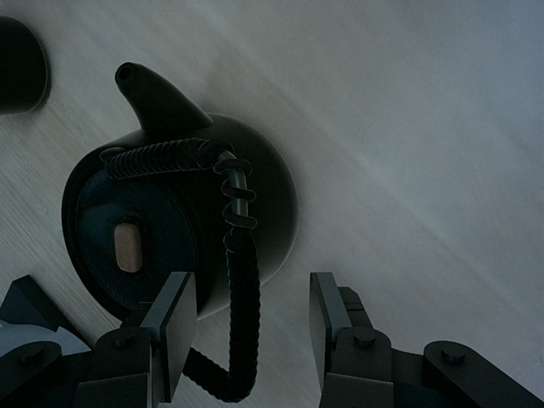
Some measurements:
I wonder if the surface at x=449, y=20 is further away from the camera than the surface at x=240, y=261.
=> yes
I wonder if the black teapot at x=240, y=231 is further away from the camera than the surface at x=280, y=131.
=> no
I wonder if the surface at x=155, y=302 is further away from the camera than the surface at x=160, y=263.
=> no
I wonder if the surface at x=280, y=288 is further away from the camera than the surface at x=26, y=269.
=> no
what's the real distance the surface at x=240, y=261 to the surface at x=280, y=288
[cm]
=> ~11.3 centimeters
